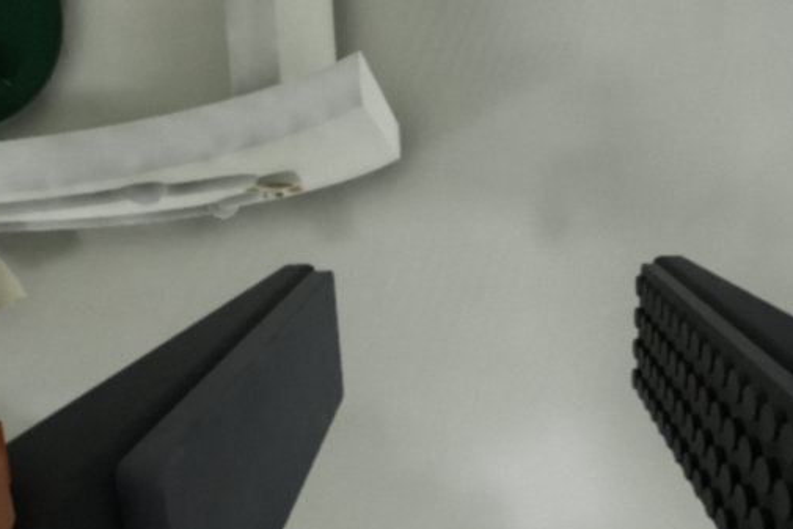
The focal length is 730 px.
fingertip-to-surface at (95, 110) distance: 120 millimeters
